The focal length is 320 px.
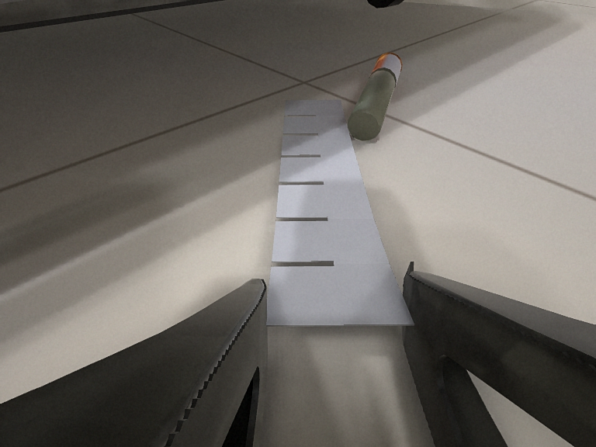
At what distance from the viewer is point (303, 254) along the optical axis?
83 millimetres

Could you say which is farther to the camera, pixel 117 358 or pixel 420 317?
pixel 420 317

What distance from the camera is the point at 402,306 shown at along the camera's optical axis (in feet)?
0.219

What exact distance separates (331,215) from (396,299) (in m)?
0.036

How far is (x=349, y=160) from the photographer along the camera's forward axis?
123 mm

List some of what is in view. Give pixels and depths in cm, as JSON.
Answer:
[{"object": "orange-capped vial", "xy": [364, 124], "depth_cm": 13.7}, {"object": "white slotted strip", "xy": [370, 285], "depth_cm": 7.3}]

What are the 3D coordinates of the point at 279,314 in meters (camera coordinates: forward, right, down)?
(0.065, -0.004, 0.018)

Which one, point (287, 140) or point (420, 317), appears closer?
point (420, 317)

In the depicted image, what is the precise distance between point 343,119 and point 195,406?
14.8cm

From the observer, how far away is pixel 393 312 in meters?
0.065

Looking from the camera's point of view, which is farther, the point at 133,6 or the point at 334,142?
the point at 334,142

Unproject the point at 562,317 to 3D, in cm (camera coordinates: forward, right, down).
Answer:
(3.8, 3.1, 1.1)

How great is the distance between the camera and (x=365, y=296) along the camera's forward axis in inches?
2.73

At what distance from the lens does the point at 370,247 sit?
0.085 metres

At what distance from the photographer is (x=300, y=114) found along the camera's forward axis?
0.517ft

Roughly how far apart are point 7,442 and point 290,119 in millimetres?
150

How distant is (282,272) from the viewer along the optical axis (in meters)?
0.077

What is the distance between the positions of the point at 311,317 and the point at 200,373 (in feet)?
0.132
